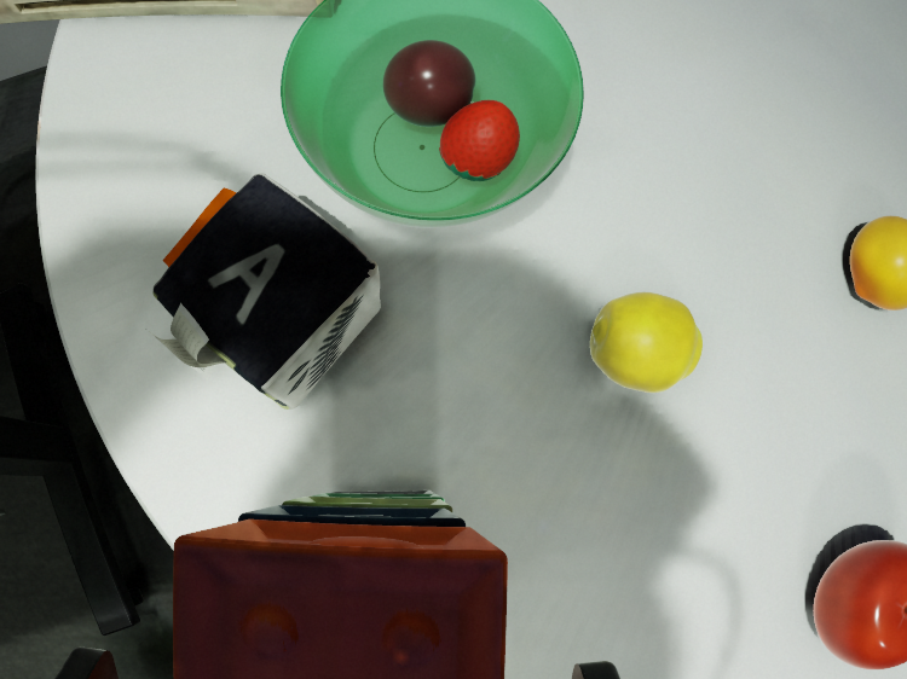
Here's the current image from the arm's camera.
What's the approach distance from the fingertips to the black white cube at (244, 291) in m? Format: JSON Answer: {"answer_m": 0.199}
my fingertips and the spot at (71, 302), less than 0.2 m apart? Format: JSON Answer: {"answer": false}
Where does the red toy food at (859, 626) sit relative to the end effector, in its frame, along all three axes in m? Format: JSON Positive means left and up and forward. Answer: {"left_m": -0.250, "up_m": -0.127, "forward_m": 0.142}
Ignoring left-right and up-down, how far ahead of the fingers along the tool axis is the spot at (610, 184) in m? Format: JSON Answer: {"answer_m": 0.310}
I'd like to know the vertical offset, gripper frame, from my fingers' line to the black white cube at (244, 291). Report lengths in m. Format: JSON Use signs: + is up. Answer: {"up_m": 0.039}
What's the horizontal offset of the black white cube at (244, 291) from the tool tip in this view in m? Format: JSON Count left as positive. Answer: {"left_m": 0.060}
